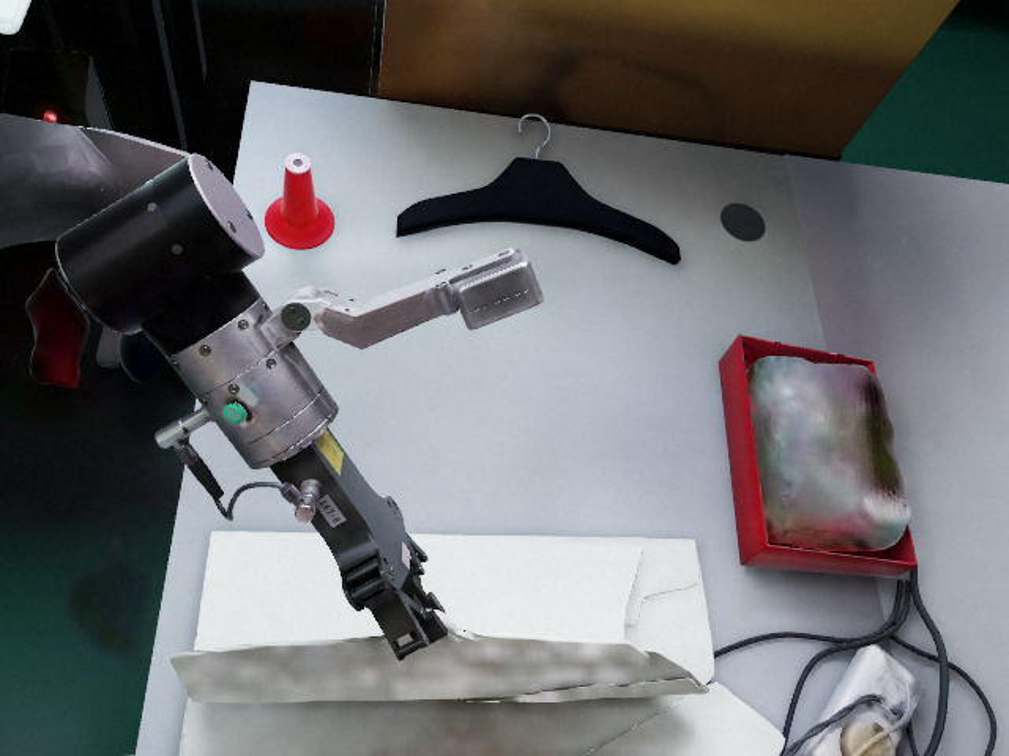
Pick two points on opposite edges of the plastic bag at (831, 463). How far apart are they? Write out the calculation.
True size ≈ 17.2 cm
Edge pixels: (818, 363), (843, 550)
Apparent size = √((843 - 818)² + (550 - 363)²) = 189 px
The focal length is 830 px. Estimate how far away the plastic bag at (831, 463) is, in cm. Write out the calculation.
Depth = focal length × true size / apparent size = 830 × 17.2 / 189 = 75.5 cm
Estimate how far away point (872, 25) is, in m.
0.879
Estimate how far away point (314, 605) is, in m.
0.638
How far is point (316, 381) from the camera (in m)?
0.441
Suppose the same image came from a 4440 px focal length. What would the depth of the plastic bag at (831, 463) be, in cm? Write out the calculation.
Depth = focal length × true size / apparent size = 4440 × 17.2 / 189 = 404.1 cm
